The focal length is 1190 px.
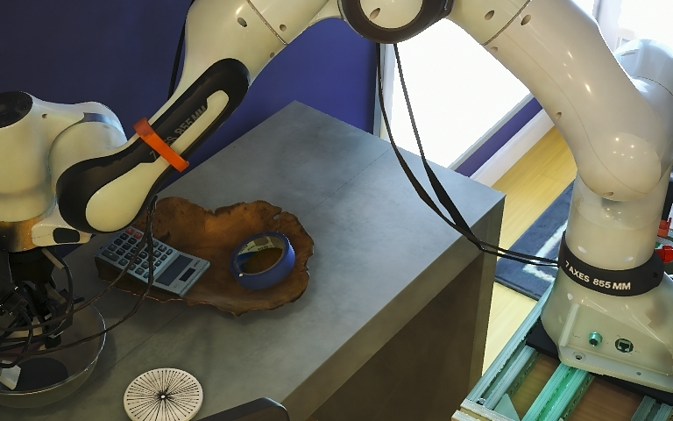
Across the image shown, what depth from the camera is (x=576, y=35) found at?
52.32 inches

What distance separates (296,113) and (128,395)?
71.0 cm

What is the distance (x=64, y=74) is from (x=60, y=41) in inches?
2.03

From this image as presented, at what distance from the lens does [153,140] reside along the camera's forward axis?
1286 millimetres

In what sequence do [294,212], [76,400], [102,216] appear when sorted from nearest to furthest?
[102,216], [76,400], [294,212]

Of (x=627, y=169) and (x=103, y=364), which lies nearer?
(x=627, y=169)

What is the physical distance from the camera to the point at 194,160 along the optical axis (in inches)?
79.19

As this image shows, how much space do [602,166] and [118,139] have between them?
542 millimetres

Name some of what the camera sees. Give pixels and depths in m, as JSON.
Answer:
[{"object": "blue tape roll", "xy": [279, 267], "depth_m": 1.701}, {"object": "white coaster", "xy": [173, 389], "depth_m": 1.578}]

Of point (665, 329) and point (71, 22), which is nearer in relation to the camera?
point (665, 329)

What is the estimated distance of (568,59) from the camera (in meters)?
1.328

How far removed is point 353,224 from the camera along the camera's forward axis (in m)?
1.868

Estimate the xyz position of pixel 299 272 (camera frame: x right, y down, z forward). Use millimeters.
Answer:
(-54, 89, 1707)

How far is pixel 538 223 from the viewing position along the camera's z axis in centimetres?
306.4

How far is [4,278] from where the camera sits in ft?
4.432

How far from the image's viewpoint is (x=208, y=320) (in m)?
1.694

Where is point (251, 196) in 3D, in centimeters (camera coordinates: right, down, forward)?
(-13.7, -2.3, 192.0)

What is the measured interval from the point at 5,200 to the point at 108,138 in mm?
139
